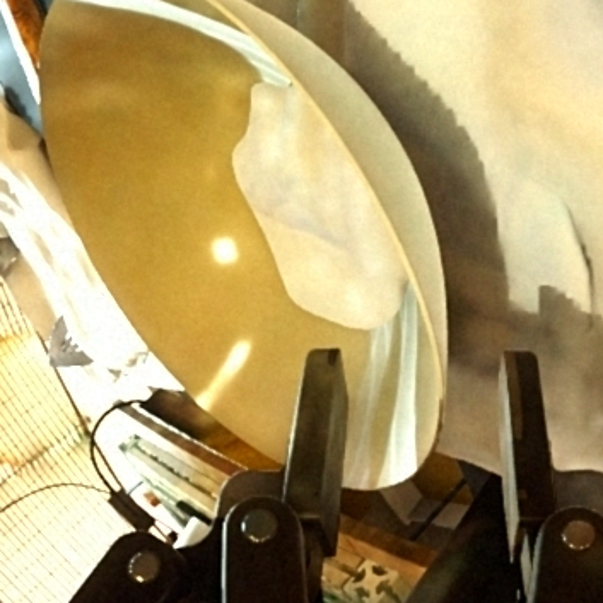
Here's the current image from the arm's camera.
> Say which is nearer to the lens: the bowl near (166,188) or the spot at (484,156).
the spot at (484,156)
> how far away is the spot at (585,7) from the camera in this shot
96 mm
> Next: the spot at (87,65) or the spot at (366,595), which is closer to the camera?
the spot at (87,65)
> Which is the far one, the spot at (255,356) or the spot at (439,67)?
the spot at (255,356)
